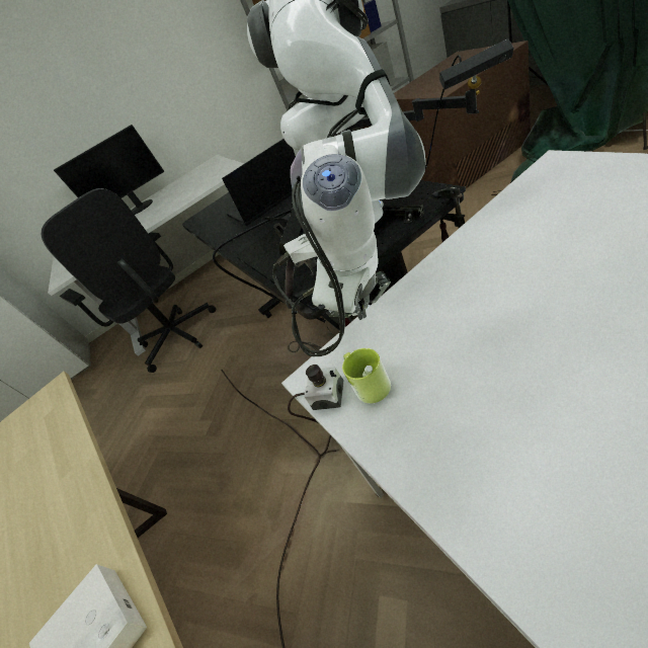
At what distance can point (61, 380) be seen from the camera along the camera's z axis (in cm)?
156.0

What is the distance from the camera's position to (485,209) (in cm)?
119.3

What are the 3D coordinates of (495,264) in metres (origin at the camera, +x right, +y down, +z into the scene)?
(0.458, -0.158, 1.002)

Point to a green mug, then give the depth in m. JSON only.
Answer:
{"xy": [361, 386], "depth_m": 0.801}

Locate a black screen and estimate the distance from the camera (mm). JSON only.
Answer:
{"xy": [257, 186], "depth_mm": 1644}

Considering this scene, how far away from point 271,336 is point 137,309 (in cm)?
83.3

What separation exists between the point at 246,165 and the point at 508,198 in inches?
39.87

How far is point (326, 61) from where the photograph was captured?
0.547 m

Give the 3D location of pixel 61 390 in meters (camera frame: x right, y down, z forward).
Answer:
(-1.053, 0.266, 1.504)

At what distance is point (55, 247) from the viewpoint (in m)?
1.868

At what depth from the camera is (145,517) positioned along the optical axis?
5.801 ft

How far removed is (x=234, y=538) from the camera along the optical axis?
1.529 meters

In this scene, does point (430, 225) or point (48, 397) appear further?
point (48, 397)

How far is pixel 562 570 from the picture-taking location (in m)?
0.529

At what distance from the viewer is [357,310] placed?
2.284 ft

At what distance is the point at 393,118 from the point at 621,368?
607 mm

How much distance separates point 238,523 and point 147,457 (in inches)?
30.57

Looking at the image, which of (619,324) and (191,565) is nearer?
(619,324)
